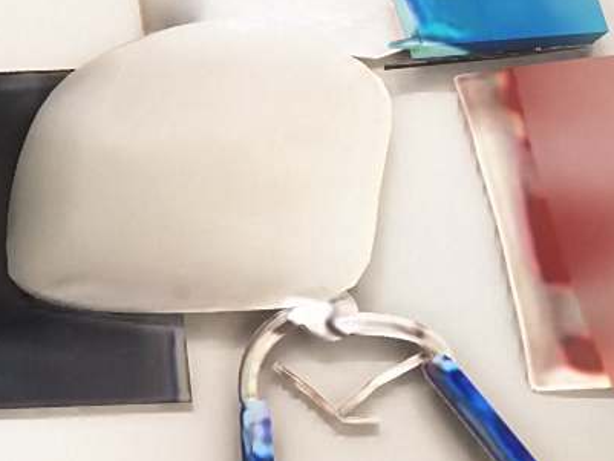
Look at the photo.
Input: Distance from the point at <359, 313> to the point at <268, 337>, in inches? Roughly is fine. Spell it out.
Output: one inch
Input: What is the true 3D distance from the point at <178, 339> to the point at <431, 118>, in inches? Roughly is fine. Spell it out.
Output: four inches
Input: Is the small blue block @ <455, 11> nearer the camera than the point at <9, 262> is? (Y/N)
Output: N
Input: From the camera's viewpoint, is the point at <431, 118> closer in than the point at <178, 339>? (Y/N)
Output: N
Input: How distant is the small blue block @ <455, 11> from the point at <9, 262>, in inches? Roughly is fine. Spell it out.
Output: six inches
Input: Depth of the point at <359, 313> from the viewer, in inches? Roughly is fine. Spell it out.
Output: six inches
Input: depth of the point at <294, 425>
I need it in inches. Roughly is fine. Spell it out.
Output: six inches
